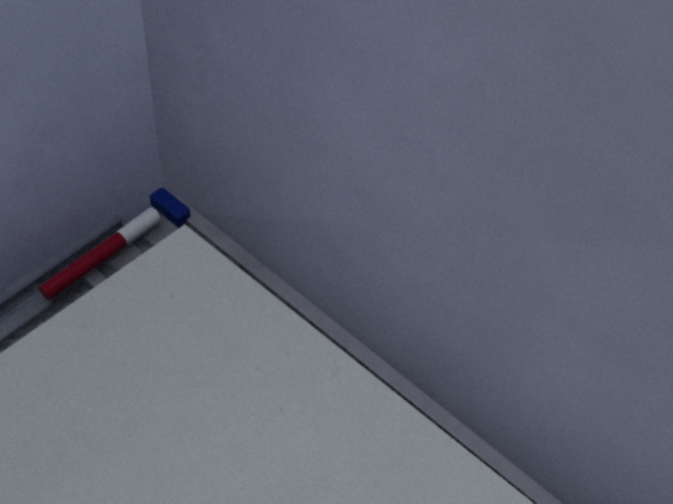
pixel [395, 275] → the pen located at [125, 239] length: 19 centimeters.
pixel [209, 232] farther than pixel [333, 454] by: 10 centimeters.
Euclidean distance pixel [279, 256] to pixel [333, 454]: 15 centimeters.
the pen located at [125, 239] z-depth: 61 centimeters.
